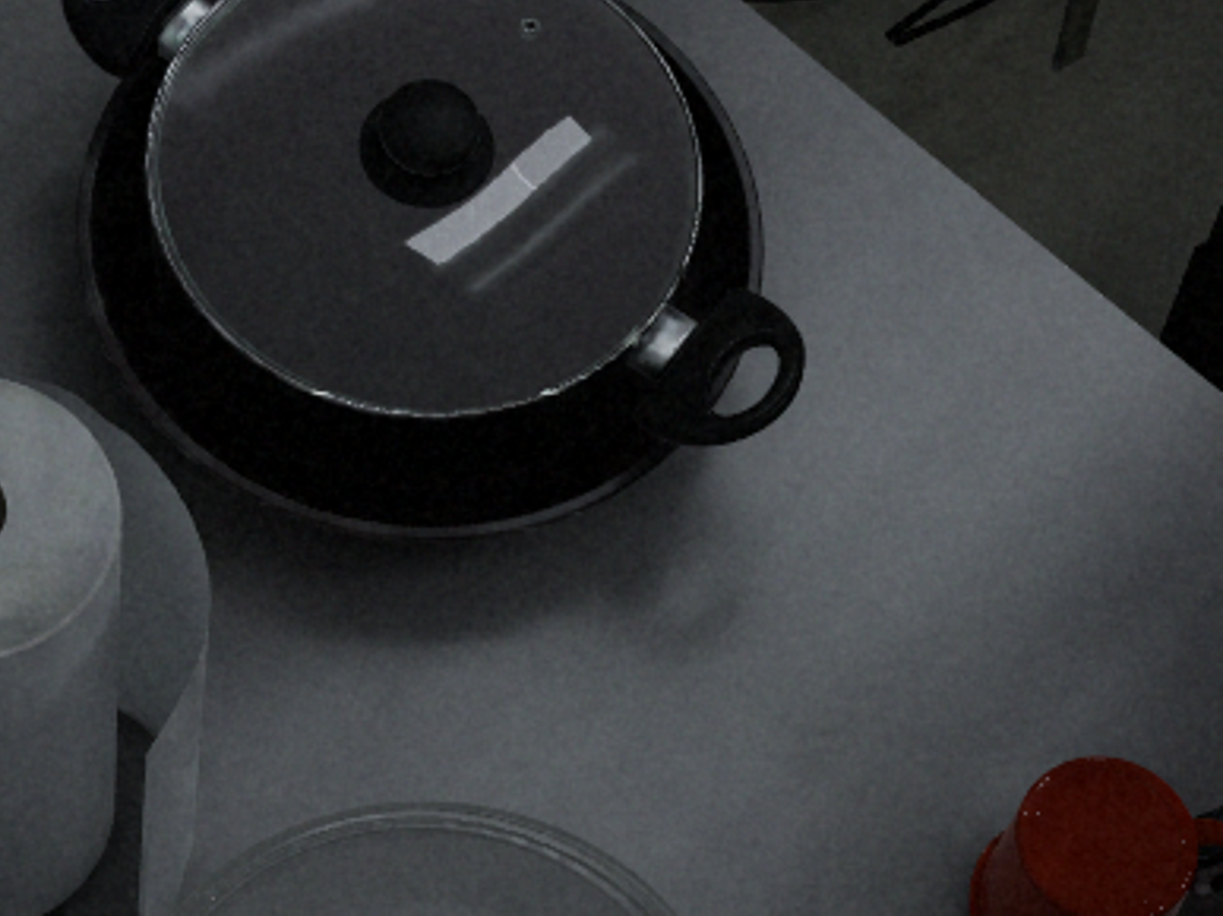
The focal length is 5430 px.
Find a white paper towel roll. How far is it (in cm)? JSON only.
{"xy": [4, 538], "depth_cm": 212.9}
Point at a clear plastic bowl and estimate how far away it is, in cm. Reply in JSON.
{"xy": [431, 870], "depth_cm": 233.8}
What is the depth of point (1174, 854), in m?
2.313
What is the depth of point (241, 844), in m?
2.375
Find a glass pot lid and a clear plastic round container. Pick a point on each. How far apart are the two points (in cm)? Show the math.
Glass pot lid: at (494, 150), depth ~ 239.2 cm
Clear plastic round container: at (267, 873), depth ~ 230.6 cm
Gap across the image ~ 32.5 cm
Depth gap = 239.2 - 230.6 = 8.6 cm
Distance = sqrt(gap across the image**2 + depth gap**2) = sqrt(32.5**2 + 8.6**2) = 33.6 cm
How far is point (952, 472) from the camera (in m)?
2.484
